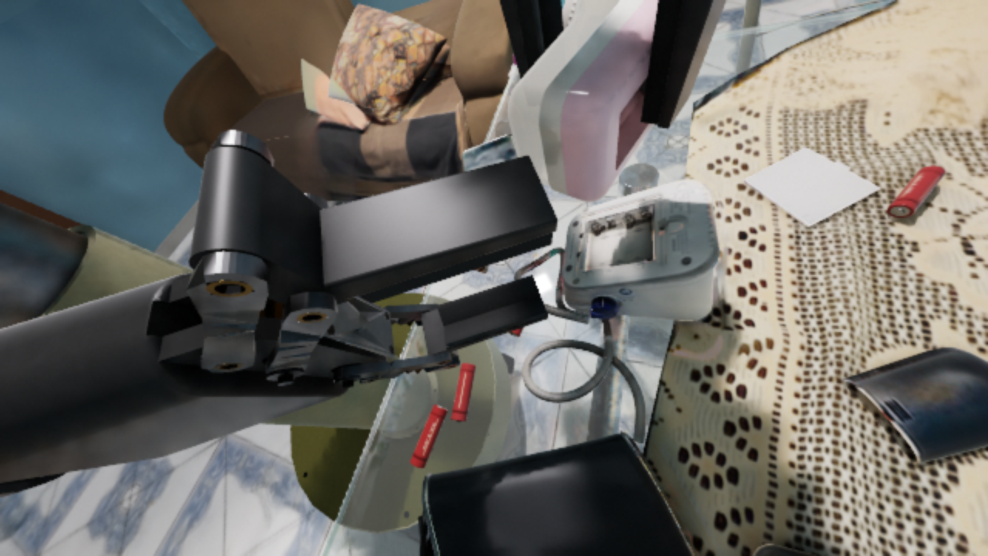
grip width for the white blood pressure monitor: 0.120 m
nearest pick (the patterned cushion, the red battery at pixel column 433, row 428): The red battery
